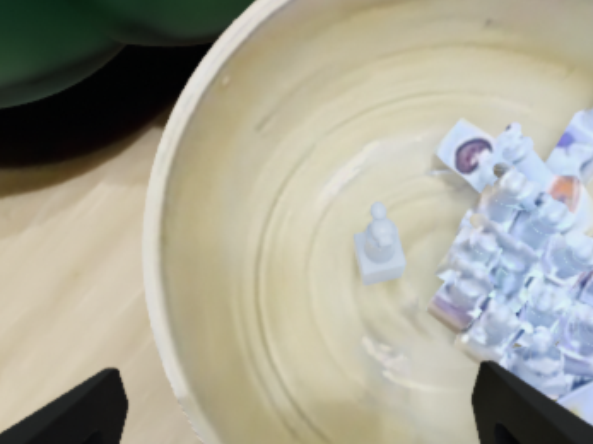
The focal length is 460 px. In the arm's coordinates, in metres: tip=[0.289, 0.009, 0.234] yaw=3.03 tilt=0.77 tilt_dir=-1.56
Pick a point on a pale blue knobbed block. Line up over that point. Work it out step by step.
Pale blue knobbed block: pixel (498, 332)
Where the gripper would land: (334, 377)
Gap right in the image: about 0.076 m
Gap up in the image: about 0.022 m
Image right, in the arm's axes = (cos(yaw), sin(yaw)) = (cos(3.03), sin(3.03)) = (-0.994, 0.111)
Image up, in the arm's axes = (-sin(yaw), cos(yaw)) = (-0.111, -0.994)
Move = gap right * image right + gap up * image up = 0.076 * (-0.994, 0.111) + 0.022 * (-0.111, -0.994) = (-0.078, -0.013) m
Goal = tip + move = (0.289, 0.009) + (-0.078, -0.013) = (0.211, -0.004) m
Distance to move = sqrt((-0.078)^2 + (-0.013)^2) = 0.079 m
Lined up already (within 0.02 m)? 0.079 >= 0.02, so no
